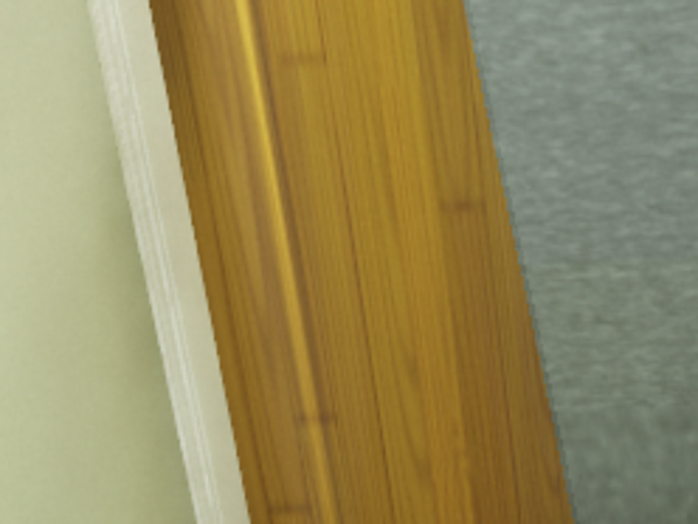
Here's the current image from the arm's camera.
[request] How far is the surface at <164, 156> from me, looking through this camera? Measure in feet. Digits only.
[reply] 5.5
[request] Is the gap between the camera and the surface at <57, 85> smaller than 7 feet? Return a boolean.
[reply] True
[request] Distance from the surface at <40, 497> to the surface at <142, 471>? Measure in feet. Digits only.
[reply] 0.8
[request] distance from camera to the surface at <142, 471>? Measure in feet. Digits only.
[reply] 5.3
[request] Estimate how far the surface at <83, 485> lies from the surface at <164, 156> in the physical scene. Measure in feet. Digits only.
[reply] 1.3
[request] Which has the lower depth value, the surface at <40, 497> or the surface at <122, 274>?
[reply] surface at <40, 497>
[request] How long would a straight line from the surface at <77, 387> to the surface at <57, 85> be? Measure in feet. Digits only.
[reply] 0.9
